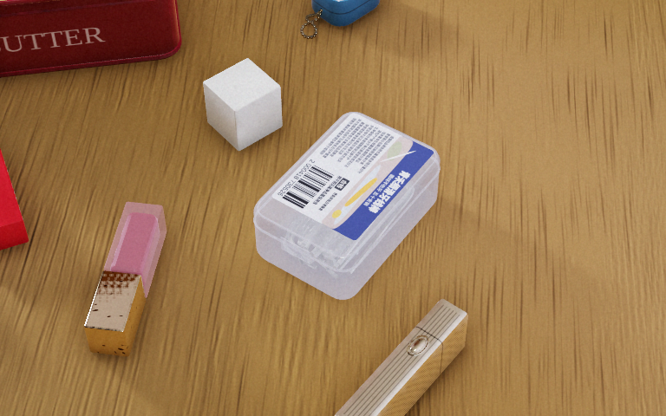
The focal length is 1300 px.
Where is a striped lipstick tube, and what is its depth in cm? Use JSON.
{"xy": [400, 365], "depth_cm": 58.7}
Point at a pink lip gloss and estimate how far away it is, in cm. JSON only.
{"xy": [133, 263], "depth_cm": 63.7}
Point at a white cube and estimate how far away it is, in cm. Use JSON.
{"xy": [237, 100], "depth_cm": 69.8}
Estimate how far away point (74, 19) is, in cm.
73.4
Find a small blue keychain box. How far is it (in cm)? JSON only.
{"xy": [335, 14], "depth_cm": 77.5}
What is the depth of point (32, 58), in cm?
75.0
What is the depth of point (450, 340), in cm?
60.3
